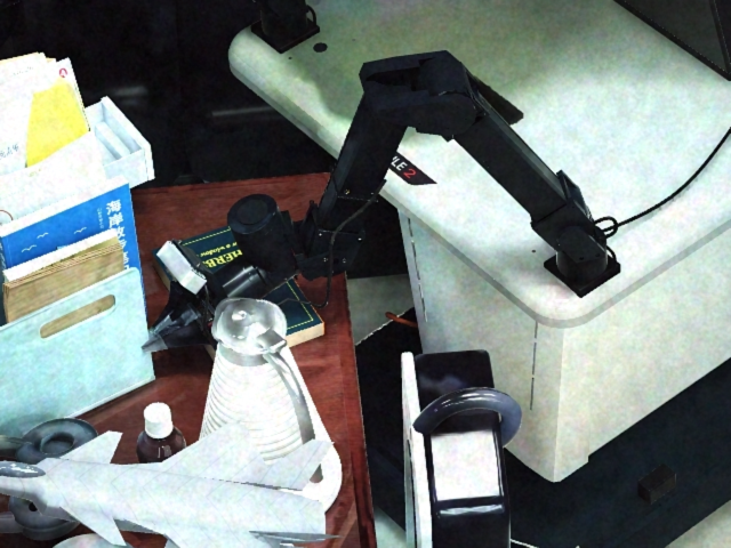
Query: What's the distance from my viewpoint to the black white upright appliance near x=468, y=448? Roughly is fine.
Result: approx. 306 cm
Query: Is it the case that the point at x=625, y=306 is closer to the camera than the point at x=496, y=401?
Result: no
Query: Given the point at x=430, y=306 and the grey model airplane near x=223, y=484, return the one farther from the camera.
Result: the point at x=430, y=306
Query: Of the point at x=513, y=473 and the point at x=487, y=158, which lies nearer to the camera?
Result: the point at x=487, y=158
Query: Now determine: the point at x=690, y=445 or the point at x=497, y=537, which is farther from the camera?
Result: the point at x=690, y=445
